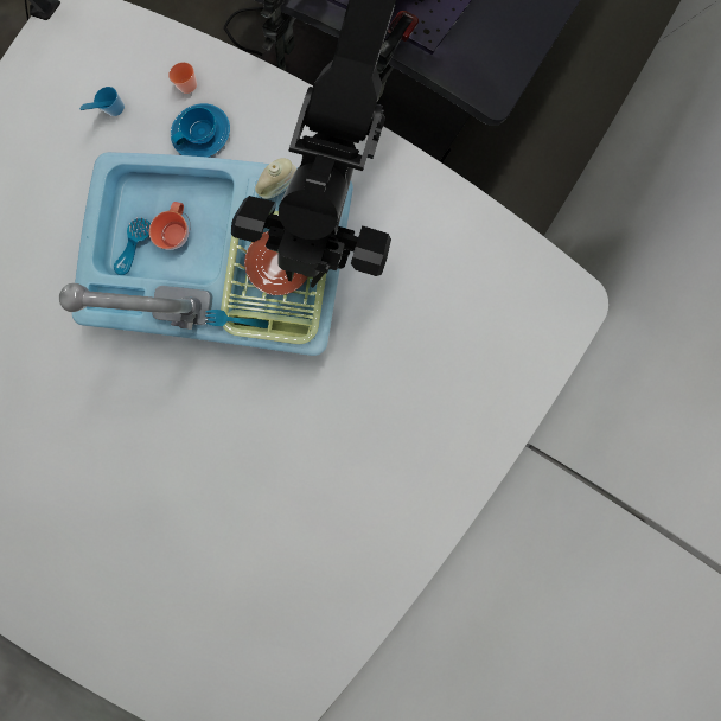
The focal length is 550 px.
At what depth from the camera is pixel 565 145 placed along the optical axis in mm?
1537

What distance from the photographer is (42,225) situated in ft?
2.662

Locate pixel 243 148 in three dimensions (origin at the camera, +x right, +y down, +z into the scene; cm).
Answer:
(-18.5, -34.9, 83.4)

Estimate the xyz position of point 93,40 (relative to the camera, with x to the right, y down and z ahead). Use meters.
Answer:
(-0.463, -0.594, 0.789)

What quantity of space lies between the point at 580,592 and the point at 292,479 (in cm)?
50.0

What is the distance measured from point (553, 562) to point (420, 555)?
12.57 inches

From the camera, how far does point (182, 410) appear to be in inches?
33.86

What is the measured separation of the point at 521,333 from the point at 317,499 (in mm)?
445

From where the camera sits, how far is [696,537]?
0.452 meters

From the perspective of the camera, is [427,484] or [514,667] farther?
[427,484]

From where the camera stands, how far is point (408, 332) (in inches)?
34.72

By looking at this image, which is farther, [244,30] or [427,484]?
[244,30]

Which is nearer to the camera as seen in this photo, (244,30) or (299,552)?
(299,552)

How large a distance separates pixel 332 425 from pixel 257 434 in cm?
12.4

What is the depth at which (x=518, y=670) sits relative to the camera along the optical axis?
1.843ft

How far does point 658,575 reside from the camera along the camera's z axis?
46.8cm

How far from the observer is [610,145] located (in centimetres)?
143.6
